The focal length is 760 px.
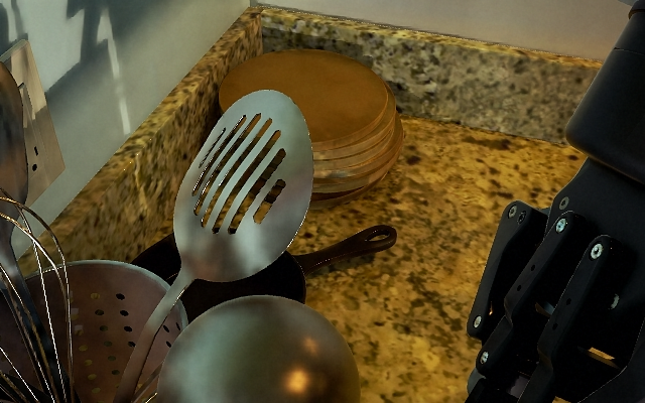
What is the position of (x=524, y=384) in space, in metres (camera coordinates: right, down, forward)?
(0.074, 0.067, 0.277)

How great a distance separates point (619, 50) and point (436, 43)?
59.3 cm

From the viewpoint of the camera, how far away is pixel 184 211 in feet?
1.29

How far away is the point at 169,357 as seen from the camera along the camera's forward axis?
33.3 centimetres

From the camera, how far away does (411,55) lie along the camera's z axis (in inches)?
32.86

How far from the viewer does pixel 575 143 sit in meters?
0.24

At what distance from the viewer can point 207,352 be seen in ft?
1.04

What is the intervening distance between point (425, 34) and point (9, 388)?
590 mm

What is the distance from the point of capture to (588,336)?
234 mm

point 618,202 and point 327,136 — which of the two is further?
point 327,136

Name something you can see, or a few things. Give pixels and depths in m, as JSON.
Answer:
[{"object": "wire whisk", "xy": [73, 393], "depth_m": 0.379}, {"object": "brown disc", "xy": [340, 185], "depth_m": 0.734}, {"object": "slotted steel spoon", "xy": [260, 245], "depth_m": 0.366}]

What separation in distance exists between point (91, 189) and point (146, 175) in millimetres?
69

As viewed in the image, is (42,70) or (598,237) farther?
(42,70)

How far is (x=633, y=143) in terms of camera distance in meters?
0.22

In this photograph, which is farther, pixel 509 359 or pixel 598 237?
pixel 509 359

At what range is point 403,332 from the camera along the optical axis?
63.5cm

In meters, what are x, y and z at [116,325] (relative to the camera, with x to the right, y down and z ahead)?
(-0.131, 0.079, 0.479)

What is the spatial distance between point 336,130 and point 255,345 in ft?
1.40
